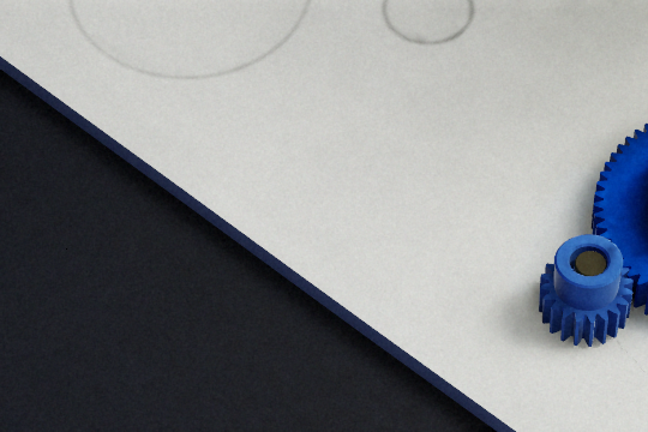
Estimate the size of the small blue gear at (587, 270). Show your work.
Real span ≈ 2.5 cm
Edges: (582, 338), (590, 234)
Span in pixels = √((590 - 582)² + (338 - 234)²) = 104 px
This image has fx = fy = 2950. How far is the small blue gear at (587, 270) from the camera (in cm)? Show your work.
Depth = focal length · real span / span in pixels = 2950 · 2.5 / 104 = 70.9 cm
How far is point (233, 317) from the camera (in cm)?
70.9
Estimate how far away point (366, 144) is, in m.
0.731
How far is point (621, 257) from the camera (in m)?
0.686
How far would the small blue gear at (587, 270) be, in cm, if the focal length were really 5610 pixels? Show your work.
Depth = focal length · real span / span in pixels = 5610 · 2.5 / 104 = 134.9 cm
